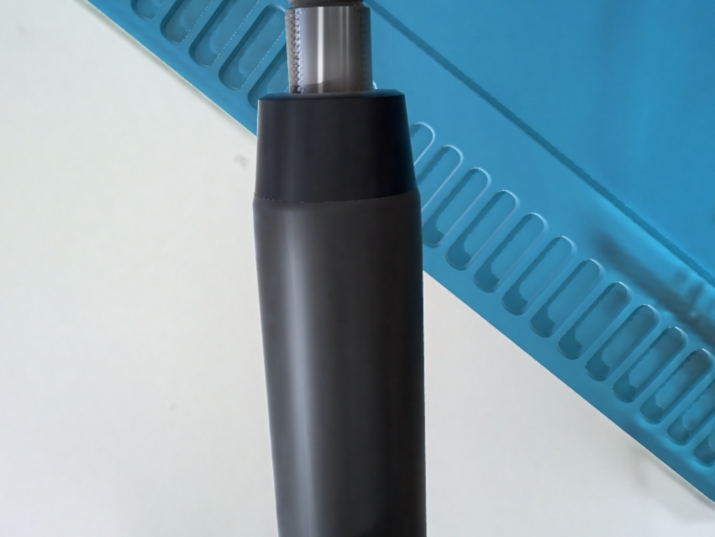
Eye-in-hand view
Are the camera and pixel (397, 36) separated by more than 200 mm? no
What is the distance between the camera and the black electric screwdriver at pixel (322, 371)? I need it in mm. 79
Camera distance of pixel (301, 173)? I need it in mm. 75
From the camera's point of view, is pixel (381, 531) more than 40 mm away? yes
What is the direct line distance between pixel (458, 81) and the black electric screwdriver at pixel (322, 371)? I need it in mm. 76
